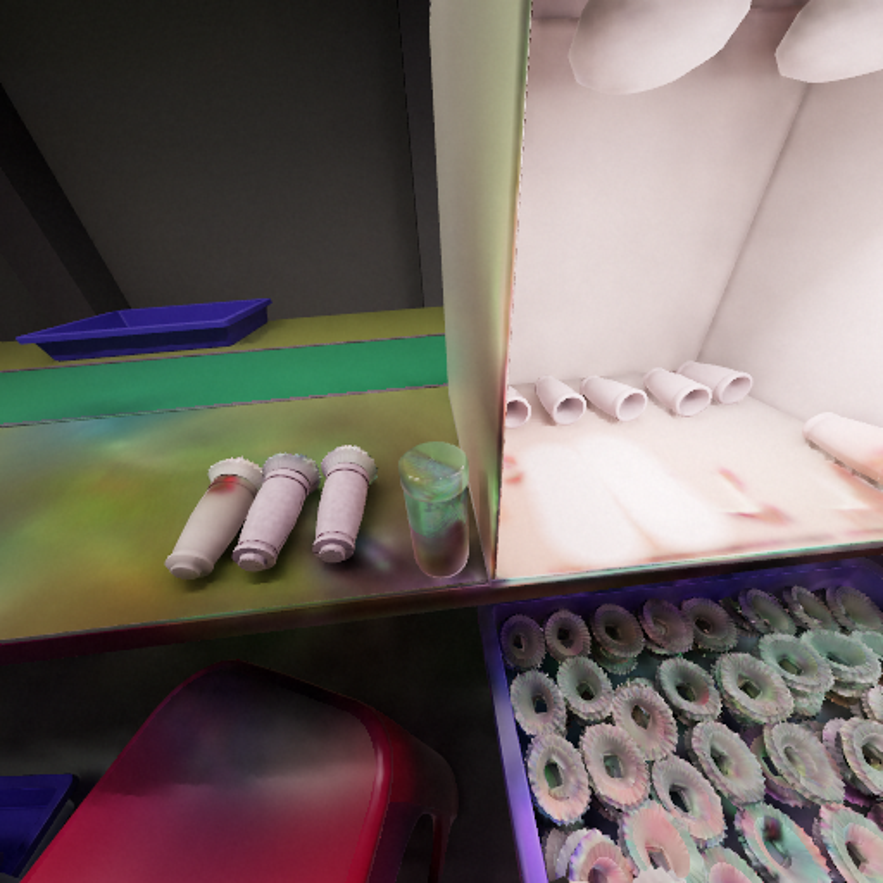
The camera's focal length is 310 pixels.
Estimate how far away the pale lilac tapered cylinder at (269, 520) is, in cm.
30.2
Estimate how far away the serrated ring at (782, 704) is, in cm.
37.4
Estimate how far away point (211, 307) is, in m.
1.232
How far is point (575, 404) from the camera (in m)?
0.468
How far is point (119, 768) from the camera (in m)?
0.369
